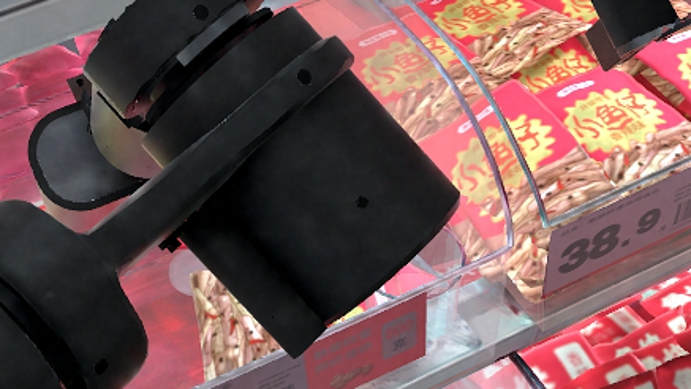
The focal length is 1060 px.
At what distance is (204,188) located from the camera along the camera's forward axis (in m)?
0.269

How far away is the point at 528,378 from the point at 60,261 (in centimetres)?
41.0

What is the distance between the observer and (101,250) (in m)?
0.250

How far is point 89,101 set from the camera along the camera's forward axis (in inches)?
17.08

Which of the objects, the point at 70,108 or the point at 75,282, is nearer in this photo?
the point at 75,282

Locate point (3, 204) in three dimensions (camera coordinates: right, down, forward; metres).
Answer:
(-0.083, 0.002, 0.255)

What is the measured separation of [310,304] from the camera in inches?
11.45

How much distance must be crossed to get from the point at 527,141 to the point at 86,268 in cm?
40.8

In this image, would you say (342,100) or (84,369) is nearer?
(84,369)

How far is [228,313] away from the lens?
575mm

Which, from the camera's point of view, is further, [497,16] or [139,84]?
[497,16]

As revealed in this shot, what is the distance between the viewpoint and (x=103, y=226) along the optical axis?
0.837 ft

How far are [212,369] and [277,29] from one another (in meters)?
0.307

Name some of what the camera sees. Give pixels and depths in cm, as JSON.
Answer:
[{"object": "little fish packet", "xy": [506, 46], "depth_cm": 68.8}]

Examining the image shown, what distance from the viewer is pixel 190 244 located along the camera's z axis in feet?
0.935

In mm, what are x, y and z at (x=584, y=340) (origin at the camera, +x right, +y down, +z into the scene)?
(161, 99, 729)

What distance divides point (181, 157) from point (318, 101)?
40 mm

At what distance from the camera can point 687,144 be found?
2.056 ft
